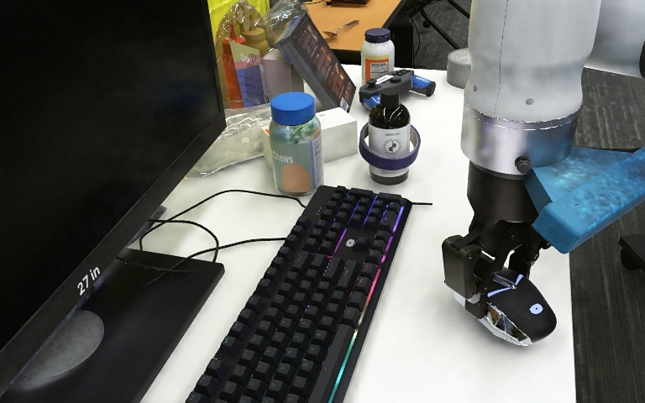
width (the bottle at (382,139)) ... 85 millimeters
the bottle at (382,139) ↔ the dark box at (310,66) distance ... 244 millimeters
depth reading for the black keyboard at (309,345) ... 539 millimeters
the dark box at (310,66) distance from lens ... 933 millimeters
